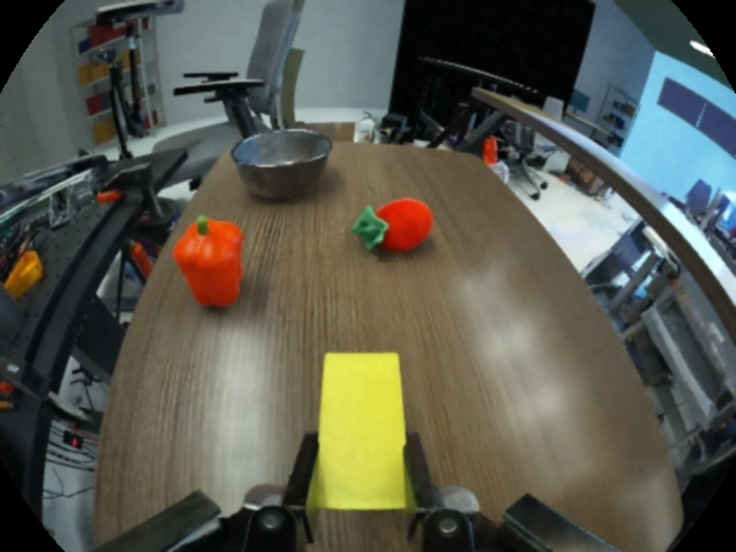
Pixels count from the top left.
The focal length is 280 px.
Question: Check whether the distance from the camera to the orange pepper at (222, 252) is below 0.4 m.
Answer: yep

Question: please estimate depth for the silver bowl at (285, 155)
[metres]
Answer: 0.347 m

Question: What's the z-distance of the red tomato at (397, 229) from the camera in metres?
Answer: 0.225 m

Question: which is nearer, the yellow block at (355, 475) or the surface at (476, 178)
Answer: the yellow block at (355, 475)

